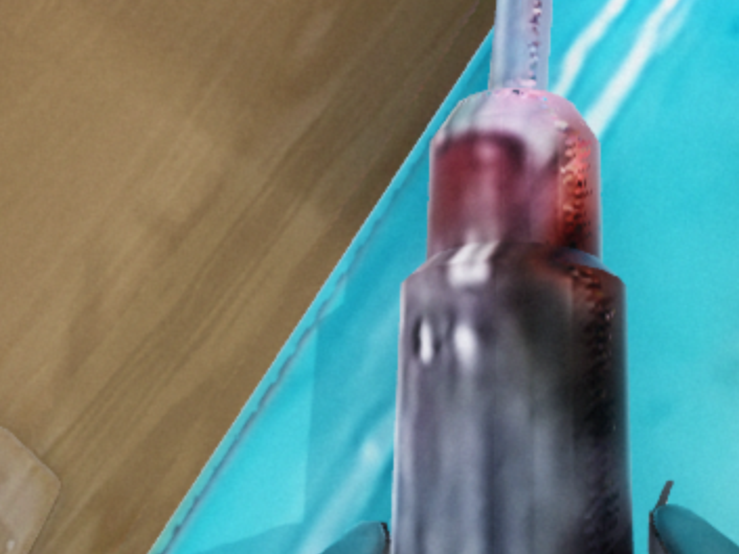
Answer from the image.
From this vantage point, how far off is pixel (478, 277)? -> 9.9 cm.
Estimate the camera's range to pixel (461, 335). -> 9.8 cm.
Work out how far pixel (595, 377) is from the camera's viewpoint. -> 9.7 cm.
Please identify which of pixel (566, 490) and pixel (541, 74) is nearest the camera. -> Pixel (566, 490).
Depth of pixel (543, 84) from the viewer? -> 11.3 cm.
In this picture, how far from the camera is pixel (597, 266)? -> 10.0 cm.
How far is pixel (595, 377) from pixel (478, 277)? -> 1.5 cm.
